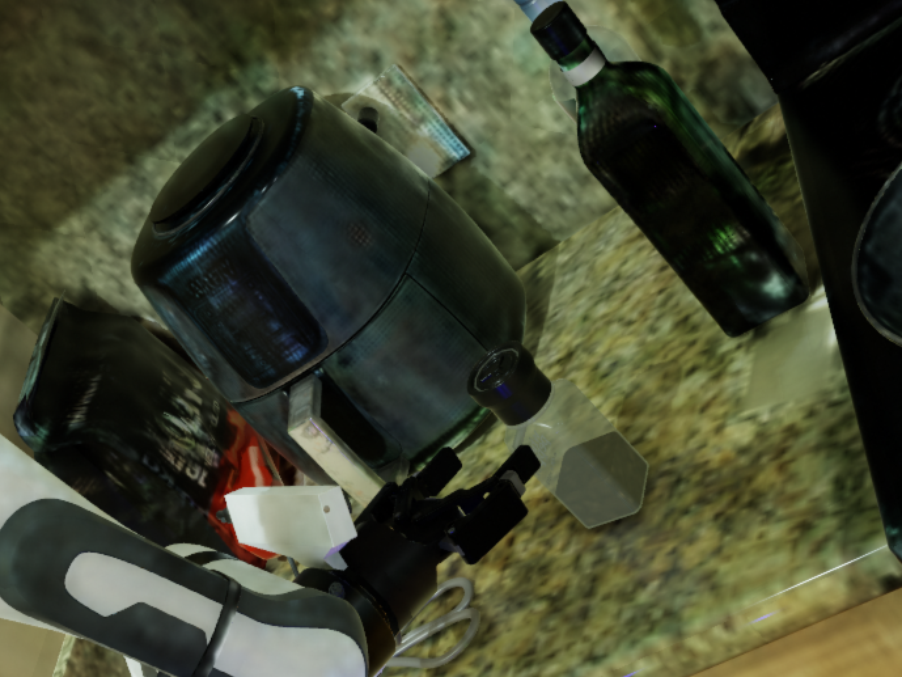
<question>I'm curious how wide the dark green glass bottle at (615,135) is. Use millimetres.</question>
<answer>94 mm</answer>
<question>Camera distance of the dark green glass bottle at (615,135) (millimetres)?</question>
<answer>1037 mm</answer>
